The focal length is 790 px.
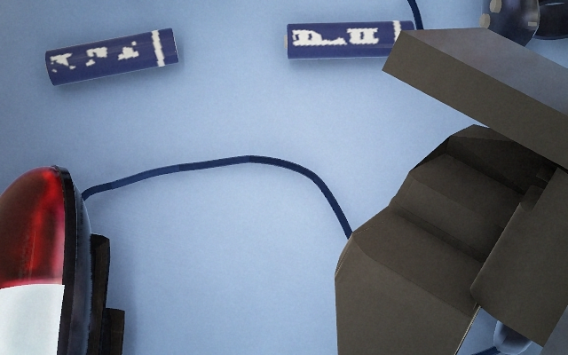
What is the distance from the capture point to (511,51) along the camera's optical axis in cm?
14.0

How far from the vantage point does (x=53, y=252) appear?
0.238 meters

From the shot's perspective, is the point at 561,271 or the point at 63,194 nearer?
the point at 561,271

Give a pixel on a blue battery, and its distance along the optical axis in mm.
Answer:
(375, 35), 304 mm

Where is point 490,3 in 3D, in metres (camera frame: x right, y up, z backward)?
(0.078, 0.065, -0.299)

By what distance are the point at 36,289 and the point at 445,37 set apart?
15.9cm

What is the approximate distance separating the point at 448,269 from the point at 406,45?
0.111ft

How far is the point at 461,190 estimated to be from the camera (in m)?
0.131

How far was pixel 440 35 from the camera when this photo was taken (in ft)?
0.383

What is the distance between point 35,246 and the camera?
0.238 meters

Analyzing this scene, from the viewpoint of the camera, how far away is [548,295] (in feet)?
0.336

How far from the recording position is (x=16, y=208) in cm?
24.6

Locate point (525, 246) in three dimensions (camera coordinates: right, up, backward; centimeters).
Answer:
(3.1, -0.9, -10.3)

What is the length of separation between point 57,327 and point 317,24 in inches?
5.92

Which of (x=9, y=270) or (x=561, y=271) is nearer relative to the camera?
(x=561, y=271)

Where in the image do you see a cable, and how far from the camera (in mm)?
(201, 166), 297 mm

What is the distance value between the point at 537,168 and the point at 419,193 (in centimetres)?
3.6

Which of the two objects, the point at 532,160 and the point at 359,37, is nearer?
the point at 532,160

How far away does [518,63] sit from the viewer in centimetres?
12.8
